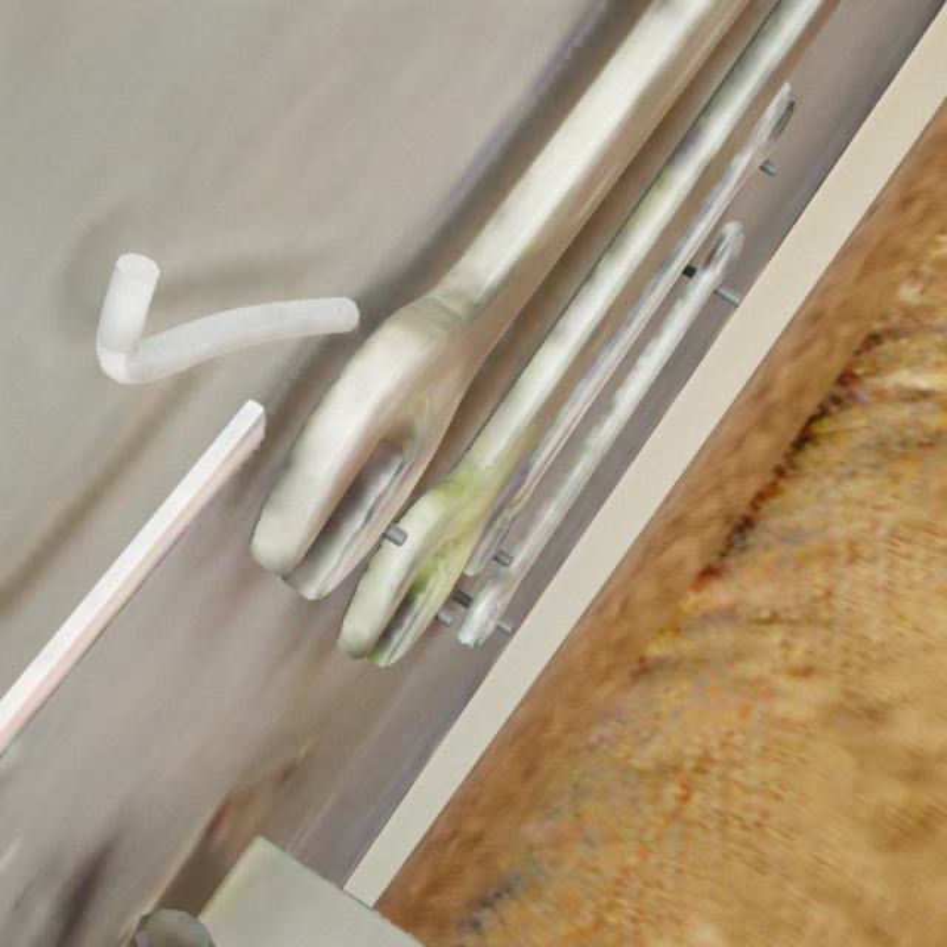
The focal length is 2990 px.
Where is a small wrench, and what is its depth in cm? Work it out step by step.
Pixel: (656, 351)
Endpoints: (464, 643), (741, 221)
Span in pixels = sqrt((741 - 464)^2 + (643 - 221)^2) = 505 px
Physical span: about 8.2 cm
Distance from the camera = focal length * physical span / span in pixels = 2990 * 8.2 / 505 = 48.6 cm
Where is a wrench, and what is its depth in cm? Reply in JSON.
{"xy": [426, 567], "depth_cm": 40.1}
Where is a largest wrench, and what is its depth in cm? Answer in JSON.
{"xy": [425, 357], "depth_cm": 32.2}
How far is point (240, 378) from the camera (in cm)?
30.4
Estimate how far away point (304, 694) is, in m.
0.415
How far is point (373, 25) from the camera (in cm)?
27.9
